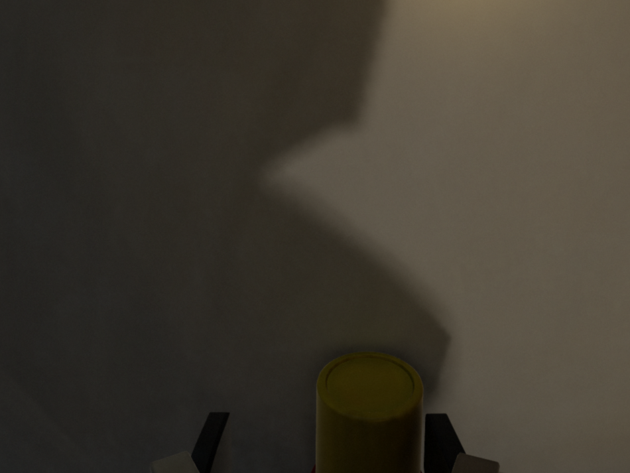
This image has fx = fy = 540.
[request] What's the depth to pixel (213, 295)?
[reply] approx. 18.9 cm
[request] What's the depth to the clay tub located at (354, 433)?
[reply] approx. 17.1 cm
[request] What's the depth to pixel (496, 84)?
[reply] approx. 15.5 cm
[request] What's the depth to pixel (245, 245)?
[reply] approx. 18.0 cm
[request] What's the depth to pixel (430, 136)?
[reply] approx. 16.2 cm
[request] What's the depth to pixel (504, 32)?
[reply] approx. 14.8 cm
